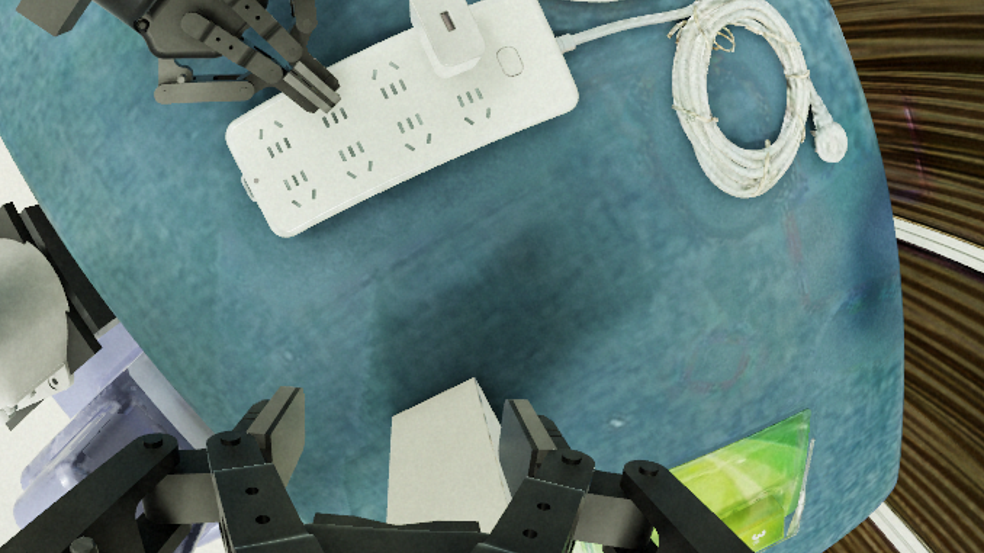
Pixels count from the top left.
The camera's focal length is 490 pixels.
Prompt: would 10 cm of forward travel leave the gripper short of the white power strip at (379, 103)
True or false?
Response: True.

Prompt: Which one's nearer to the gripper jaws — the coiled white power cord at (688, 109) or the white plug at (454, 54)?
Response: The white plug.

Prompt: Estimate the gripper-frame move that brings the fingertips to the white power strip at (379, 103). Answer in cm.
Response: Left 1.9 cm, then up 13.7 cm, then forward 17.6 cm.

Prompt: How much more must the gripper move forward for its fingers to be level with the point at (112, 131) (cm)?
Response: Approx. 20.5 cm.

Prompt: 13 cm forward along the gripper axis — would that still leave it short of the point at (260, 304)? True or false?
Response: True.

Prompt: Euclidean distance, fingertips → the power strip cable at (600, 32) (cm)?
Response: Approx. 30.2 cm.

